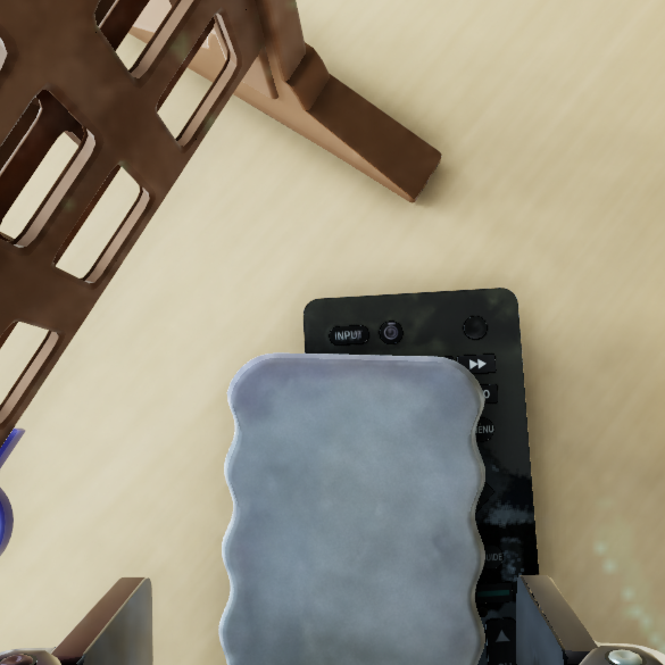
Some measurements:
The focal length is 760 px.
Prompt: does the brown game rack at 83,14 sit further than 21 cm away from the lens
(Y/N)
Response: N

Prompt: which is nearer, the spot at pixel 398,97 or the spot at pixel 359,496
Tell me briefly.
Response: The spot at pixel 359,496, by the look of it.

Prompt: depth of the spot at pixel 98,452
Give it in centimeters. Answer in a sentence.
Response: That's 21.4 cm.

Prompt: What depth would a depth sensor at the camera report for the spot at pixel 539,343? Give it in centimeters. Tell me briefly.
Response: 21.2 cm, roughly.

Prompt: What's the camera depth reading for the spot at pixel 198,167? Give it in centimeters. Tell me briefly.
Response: Somewhere near 22.3 cm.

